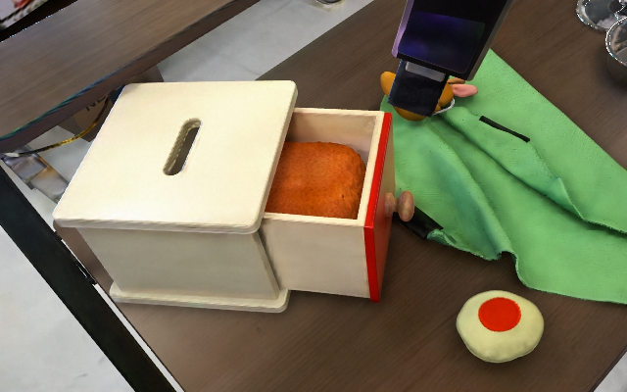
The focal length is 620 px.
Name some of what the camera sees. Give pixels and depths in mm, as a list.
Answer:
- yellow plush (491,312): 411 mm
- wooden box (201,185): 427 mm

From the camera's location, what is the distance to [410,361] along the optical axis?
1.420ft

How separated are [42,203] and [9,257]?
18.1 cm

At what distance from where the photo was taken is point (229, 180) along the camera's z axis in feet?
1.40

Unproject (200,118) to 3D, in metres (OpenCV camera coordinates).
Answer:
(-0.087, -0.060, 0.477)

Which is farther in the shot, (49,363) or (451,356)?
(49,363)

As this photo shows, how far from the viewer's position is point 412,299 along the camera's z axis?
0.47 m

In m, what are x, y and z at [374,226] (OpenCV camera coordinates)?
(0.040, 0.020, 0.406)

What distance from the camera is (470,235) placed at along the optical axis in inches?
19.31

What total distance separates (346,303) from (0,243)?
1.43 metres

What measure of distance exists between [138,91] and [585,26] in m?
0.46

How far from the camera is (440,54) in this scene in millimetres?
223

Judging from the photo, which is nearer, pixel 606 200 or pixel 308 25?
pixel 606 200

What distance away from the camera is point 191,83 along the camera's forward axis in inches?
20.01

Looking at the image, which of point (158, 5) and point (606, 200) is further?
point (158, 5)

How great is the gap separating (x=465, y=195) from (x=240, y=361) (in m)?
0.22

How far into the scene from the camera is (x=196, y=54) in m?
2.05

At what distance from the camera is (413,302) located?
463mm
